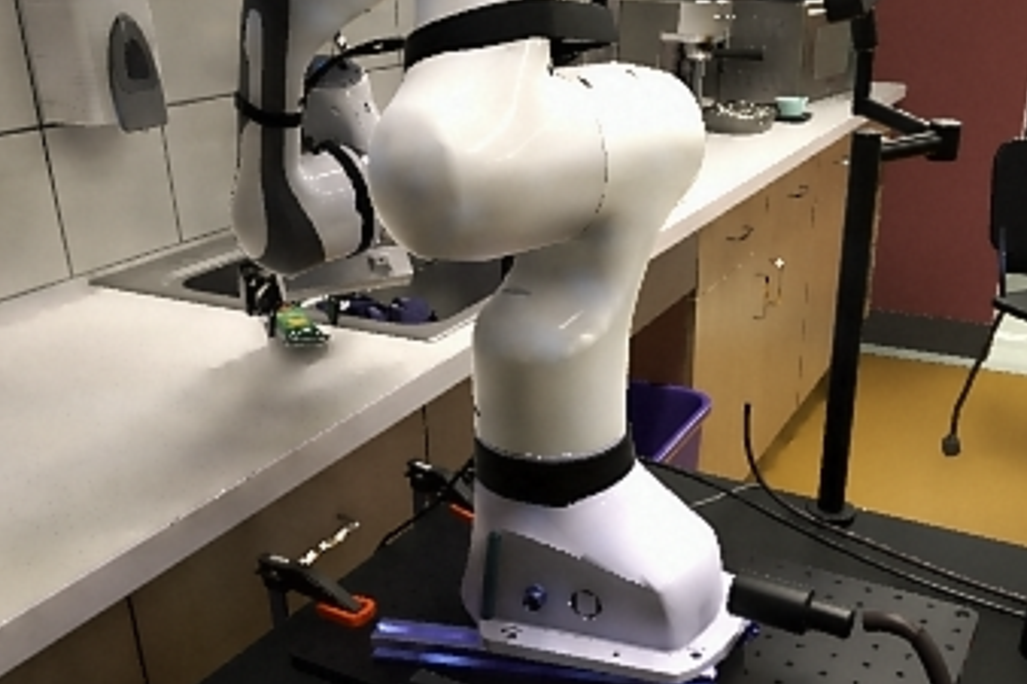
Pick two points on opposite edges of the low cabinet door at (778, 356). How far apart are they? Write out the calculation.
Physical span ≈ 55.6 cm
Edge pixels: (772, 440), (788, 225)
Apparent span = sqrt((788 - 772)^2 + (440 - 225)^2) = 216 px
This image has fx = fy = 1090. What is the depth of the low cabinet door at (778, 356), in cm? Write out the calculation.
Depth = focal length * physical span / apparent span = 1090 * 55.6 / 216 = 280.6 cm
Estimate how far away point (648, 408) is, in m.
2.126
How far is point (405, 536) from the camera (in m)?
1.004
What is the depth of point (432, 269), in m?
1.715
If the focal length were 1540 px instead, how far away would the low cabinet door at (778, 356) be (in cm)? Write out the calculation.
Depth = focal length * physical span / apparent span = 1540 * 55.6 / 216 = 396.4 cm
